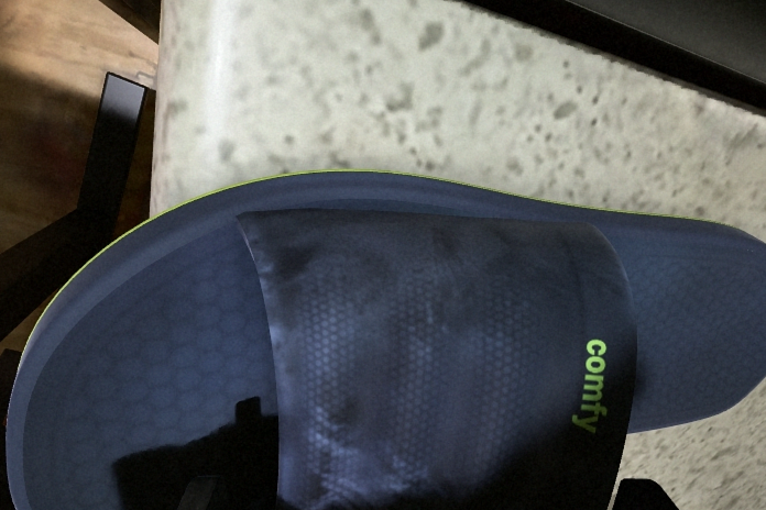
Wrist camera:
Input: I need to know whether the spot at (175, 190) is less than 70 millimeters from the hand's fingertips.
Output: nope
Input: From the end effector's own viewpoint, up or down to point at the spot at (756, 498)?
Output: down
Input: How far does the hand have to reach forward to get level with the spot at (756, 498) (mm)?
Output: about 112 millimeters
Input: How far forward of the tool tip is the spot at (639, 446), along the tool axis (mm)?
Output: about 82 millimeters
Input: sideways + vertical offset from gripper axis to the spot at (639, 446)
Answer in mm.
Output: 131 millimeters to the right, 81 millimeters down
